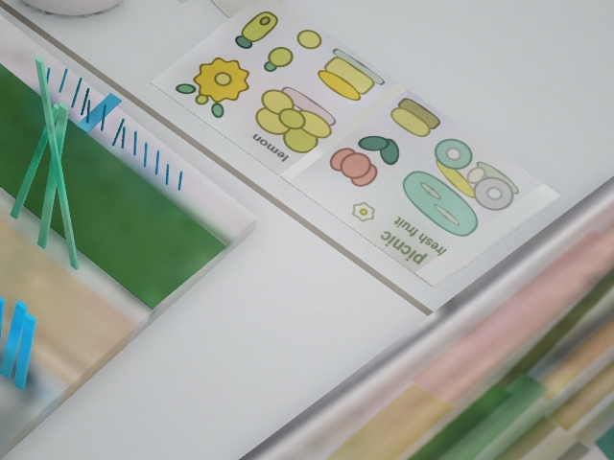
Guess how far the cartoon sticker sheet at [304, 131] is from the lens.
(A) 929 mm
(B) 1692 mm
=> (A) 929 mm
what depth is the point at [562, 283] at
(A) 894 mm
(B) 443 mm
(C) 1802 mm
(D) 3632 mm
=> (A) 894 mm
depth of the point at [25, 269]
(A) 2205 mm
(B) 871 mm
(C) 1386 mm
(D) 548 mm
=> (B) 871 mm
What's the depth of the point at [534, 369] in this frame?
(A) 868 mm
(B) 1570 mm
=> (A) 868 mm
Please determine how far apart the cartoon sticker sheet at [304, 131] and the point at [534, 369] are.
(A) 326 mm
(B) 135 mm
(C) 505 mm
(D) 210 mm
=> (B) 135 mm
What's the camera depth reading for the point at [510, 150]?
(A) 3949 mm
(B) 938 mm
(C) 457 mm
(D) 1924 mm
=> (B) 938 mm
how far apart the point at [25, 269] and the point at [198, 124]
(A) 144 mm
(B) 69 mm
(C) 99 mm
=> (C) 99 mm
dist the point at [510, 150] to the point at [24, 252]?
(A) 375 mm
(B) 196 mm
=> (B) 196 mm
